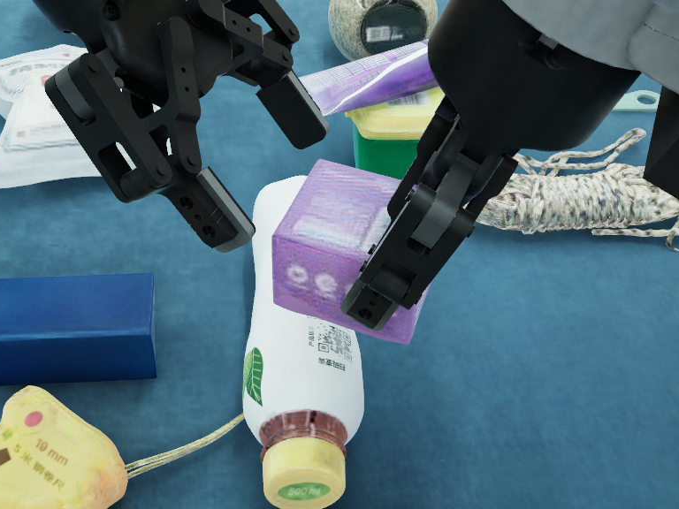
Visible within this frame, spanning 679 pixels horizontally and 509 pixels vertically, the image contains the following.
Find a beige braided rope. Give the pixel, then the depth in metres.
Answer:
[547, 196], 0.643 metres

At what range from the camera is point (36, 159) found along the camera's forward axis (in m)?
0.64

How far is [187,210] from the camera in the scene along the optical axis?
397 millimetres

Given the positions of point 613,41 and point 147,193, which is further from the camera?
point 147,193

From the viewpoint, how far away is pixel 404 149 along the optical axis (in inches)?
25.43

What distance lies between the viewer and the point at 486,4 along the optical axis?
0.32 metres

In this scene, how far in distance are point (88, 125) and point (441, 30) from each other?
0.472ft

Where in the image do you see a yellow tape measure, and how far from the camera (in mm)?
[34, 459], 450 mm

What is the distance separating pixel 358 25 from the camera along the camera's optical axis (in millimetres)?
785

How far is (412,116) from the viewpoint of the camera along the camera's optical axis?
2.075 ft

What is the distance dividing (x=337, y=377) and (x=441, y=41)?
0.20m

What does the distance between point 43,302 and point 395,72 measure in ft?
0.91

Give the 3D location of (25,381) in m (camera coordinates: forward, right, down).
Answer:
(0.529, -0.180, 0.073)

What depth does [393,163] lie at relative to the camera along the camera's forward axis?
0.65 meters

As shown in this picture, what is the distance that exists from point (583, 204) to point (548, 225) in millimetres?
29

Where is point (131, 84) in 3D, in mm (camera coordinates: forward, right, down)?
(396, -90, -73)

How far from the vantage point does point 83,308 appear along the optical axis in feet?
1.73

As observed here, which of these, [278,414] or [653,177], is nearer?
[653,177]

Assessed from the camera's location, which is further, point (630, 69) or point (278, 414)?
point (278, 414)
